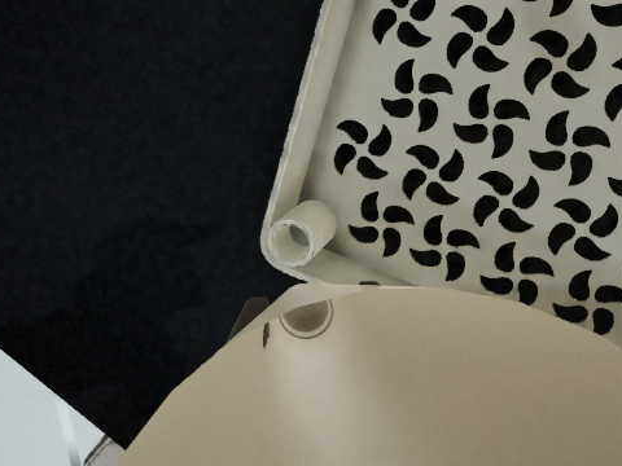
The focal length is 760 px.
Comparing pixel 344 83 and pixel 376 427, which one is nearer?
pixel 376 427

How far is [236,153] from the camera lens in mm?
318

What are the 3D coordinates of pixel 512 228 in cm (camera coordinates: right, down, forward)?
(8.0, -0.2, 30.4)

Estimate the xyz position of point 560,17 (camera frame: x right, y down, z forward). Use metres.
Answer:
(0.085, -0.073, 0.260)

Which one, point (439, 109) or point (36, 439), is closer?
point (439, 109)

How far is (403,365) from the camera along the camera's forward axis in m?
0.072

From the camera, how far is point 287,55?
0.300 meters

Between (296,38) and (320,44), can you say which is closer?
(320,44)

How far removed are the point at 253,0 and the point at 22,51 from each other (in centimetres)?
10.5

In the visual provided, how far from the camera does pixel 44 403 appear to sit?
4.749 feet

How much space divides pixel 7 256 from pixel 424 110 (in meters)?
0.207

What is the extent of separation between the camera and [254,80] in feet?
1.004

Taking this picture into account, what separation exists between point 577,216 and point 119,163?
0.191 meters

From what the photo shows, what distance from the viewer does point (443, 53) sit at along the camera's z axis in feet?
0.903

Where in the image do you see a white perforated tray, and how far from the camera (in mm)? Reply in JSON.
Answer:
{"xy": [298, 189], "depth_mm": 304}

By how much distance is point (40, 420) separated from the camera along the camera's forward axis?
1463 millimetres

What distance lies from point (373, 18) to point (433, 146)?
0.052m

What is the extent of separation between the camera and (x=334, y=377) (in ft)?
0.371
